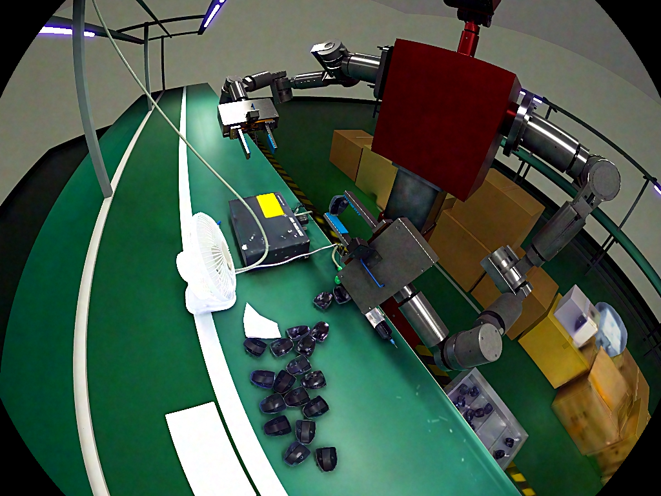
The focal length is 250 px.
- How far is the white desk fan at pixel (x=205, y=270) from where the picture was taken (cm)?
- 36 centimetres
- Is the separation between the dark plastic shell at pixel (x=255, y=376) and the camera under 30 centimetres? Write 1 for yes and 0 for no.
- 0
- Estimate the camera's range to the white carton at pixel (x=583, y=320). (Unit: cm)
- 94 centimetres
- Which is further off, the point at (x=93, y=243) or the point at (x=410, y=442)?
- The point at (x=93, y=243)
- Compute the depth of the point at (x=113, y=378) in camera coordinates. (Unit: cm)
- 32 centimetres
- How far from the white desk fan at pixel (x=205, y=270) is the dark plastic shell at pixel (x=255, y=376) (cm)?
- 21 centimetres
